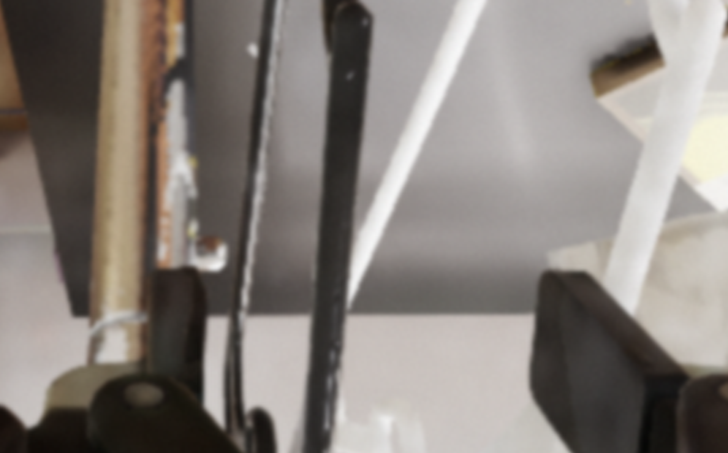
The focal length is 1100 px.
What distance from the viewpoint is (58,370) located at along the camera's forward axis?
1.242m

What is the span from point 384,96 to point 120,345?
1.448 feet

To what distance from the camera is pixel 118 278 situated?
0.242 metres

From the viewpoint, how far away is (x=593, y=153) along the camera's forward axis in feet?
2.410

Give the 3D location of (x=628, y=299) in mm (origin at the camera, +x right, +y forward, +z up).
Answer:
(49, 218, -13)

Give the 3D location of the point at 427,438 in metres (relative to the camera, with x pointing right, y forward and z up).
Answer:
(0.066, 1.264, -0.232)

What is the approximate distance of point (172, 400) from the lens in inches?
4.75

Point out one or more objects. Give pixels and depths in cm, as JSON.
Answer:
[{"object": "clothes rack", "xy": [164, 126], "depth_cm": 26.4}, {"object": "black clothes hanger", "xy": [346, 63], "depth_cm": 18.1}]

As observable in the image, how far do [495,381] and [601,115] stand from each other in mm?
660

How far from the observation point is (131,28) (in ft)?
0.913

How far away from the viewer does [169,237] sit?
24.9 centimetres

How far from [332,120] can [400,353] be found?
113.8cm

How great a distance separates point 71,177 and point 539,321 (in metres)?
0.565

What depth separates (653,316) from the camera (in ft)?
0.985

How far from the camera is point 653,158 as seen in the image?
20.4 centimetres
